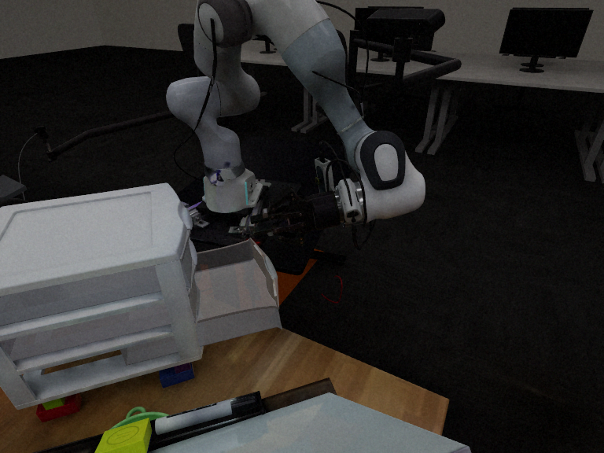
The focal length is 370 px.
(1) What's the camera depth reading for point (63,377)?
A) 324 mm
B) 661 mm
Solution: B
(2) Please tell me the depth of point (9,406) as seen from the camera.
A) 166 mm
B) 685 mm
C) 337 mm
Solution: B
(3) How far from the camera would you say point (268,32) is?
A) 678 mm
B) 351 mm
Solution: A
(4) dist point (349,61) to point (566,450)?
A) 3919 mm
B) 1608 mm
C) 6119 mm
D) 2510 mm
Solution: B
(5) Say the depth of point (213,158).
A) 634 mm
B) 1062 mm
Solution: B
(6) distance camera point (566,450)
A) 2129 mm
B) 1287 mm
Solution: B
(7) Given 3000 mm, is point (349,61) nearer the camera than that?
A) No
B) Yes
Solution: B
